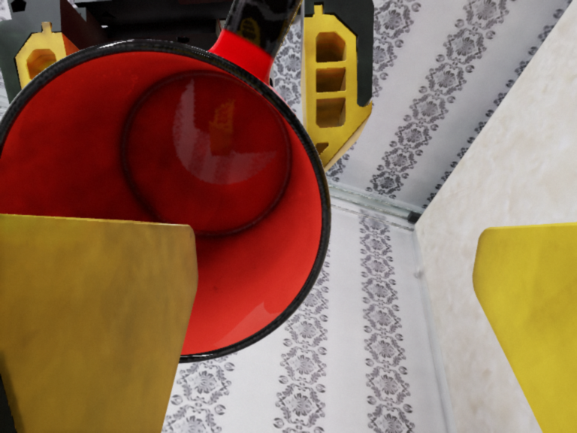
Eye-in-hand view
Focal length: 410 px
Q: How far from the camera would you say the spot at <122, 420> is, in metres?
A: Around 0.053 m
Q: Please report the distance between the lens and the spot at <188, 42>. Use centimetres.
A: Around 19.8 cm
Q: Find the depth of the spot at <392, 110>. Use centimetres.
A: Around 77.5 cm
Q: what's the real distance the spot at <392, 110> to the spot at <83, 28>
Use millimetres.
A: Around 679 mm
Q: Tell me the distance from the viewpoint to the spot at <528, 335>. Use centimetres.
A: Around 7.1 cm
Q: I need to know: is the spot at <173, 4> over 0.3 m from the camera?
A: No
